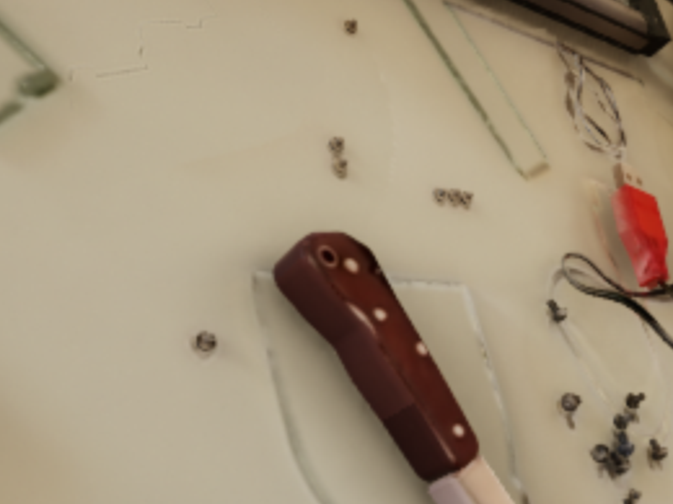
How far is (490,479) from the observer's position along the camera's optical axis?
0.669 ft

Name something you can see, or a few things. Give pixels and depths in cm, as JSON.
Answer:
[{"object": "knife", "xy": [443, 443], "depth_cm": 19.9}, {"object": "red usb connector", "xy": [635, 231], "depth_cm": 30.2}]

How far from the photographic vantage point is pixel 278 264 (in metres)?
0.212

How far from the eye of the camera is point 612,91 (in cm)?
35.9

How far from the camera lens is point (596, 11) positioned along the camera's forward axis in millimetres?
360

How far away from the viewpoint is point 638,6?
386 mm

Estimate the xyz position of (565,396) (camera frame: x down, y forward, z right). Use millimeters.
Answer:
(44, 250, 70)

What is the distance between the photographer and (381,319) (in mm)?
207

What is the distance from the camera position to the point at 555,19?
0.367 metres

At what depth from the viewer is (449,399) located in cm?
20.7
